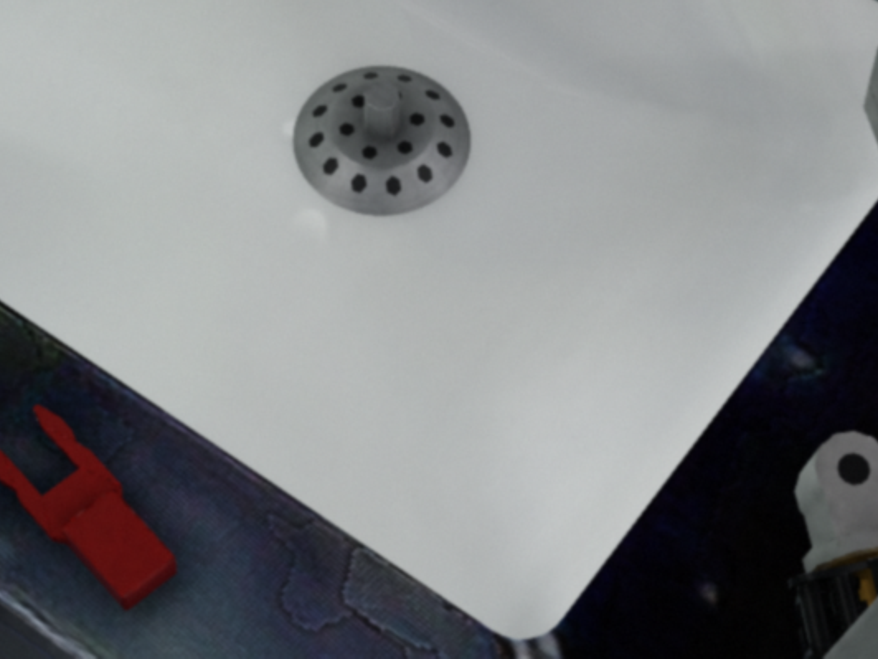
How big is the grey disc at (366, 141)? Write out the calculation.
Real size ≈ 7.5 cm
Edge pixels: (292, 141), (469, 141)
Apparent size = 469 − 292 = 177 px
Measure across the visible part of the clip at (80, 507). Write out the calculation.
Real size ≈ 3.0 cm
Edge pixels: (48, 536), (115, 477)
Apparent size = √((115 − 48)² + (536 − 477)²) = 89 px
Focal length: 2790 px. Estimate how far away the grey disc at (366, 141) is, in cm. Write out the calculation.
Depth = focal length × real size / apparent size = 2790 × 7.5 / 177 = 118.2 cm
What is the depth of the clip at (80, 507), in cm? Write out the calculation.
Depth = focal length × real size / apparent size = 2790 × 3.0 / 89 = 94.0 cm
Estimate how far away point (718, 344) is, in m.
1.069
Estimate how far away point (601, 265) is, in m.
1.135
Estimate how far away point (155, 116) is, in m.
1.180
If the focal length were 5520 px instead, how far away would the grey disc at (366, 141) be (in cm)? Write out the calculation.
Depth = focal length × real size / apparent size = 5520 × 7.5 / 177 = 233.9 cm
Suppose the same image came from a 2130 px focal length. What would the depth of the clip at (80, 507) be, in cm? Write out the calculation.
Depth = focal length × real size / apparent size = 2130 × 3.0 / 89 = 71.8 cm
